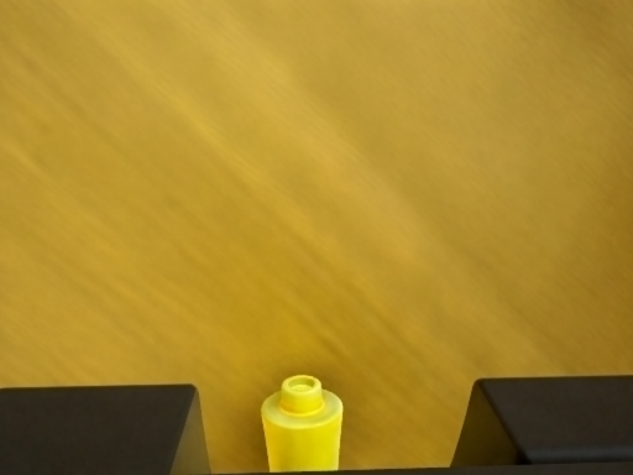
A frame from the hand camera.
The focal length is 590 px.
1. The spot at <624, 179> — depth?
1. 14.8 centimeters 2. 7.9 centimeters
1.
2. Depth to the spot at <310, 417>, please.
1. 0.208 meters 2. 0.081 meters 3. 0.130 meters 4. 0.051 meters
3.
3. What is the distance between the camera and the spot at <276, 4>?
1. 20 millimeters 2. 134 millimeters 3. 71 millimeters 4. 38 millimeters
2.
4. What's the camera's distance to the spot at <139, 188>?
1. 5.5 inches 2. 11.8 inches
1.
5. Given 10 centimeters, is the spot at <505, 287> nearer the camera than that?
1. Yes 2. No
2.
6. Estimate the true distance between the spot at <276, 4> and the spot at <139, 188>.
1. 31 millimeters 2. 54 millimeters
2.
